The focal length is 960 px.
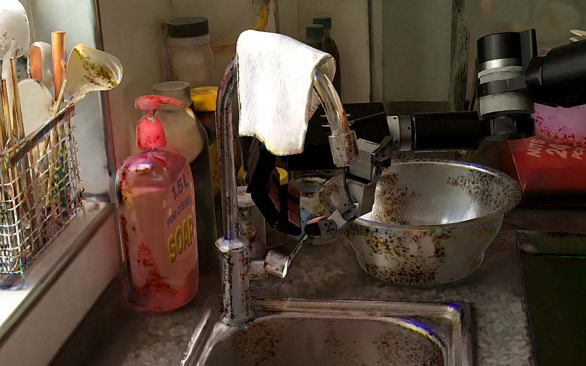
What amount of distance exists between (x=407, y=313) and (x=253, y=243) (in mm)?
260

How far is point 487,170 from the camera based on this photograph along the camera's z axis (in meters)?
1.42

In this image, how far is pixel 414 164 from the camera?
4.855 ft

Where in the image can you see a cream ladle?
(87, 74)

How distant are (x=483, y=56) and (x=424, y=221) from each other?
0.33m

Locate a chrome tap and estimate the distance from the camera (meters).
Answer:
[231, 246], 1.203 meters

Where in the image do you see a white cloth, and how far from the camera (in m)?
[269,65], 1.049 m

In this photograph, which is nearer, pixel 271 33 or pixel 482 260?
pixel 271 33

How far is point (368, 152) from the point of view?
115.0 centimetres

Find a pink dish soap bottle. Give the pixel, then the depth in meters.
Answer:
(169, 190), 1.217 meters

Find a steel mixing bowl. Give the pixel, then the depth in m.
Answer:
(422, 211), 1.479 m

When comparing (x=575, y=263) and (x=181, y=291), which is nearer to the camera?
(x=181, y=291)

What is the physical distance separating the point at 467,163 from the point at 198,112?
413 mm

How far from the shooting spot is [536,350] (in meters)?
1.55

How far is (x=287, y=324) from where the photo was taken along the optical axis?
49.86 inches

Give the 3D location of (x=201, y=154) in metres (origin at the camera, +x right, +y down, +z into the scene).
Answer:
(-0.128, -0.040, 1.336)

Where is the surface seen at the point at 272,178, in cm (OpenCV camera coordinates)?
(-2.7, -0.6, 129.5)

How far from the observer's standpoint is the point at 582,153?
1581mm

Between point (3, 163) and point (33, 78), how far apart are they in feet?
0.62

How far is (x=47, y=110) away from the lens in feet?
3.87

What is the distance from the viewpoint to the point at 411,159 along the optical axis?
58.65 inches

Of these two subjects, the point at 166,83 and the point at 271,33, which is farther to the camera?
the point at 166,83

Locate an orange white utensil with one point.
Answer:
(40,56)
